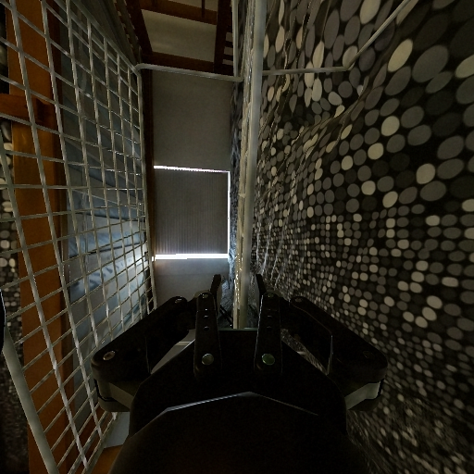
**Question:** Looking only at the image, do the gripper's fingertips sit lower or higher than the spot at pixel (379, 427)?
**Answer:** higher

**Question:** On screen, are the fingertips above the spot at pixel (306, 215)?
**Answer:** no

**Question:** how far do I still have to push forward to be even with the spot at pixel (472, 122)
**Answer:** about 3.7 cm

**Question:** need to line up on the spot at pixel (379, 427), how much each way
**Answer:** right by 20.2 cm; down by 23.8 cm

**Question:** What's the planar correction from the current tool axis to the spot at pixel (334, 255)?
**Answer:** right by 18.5 cm; down by 2.7 cm

